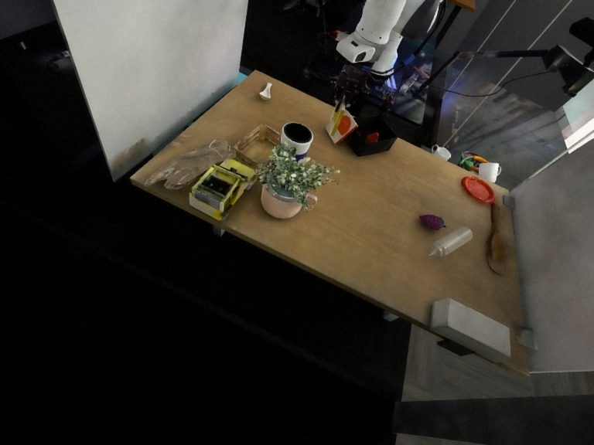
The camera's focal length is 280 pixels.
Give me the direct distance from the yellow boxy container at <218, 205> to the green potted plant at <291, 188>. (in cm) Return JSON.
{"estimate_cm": 17.8}
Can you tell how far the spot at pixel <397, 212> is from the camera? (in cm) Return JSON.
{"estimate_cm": 92.9}
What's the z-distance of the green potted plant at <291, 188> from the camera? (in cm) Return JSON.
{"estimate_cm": 68.3}
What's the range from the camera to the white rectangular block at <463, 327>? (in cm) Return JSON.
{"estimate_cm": 68.4}
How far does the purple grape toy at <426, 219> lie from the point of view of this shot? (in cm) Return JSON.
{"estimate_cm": 89.7}
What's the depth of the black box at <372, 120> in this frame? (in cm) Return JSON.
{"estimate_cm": 111.6}
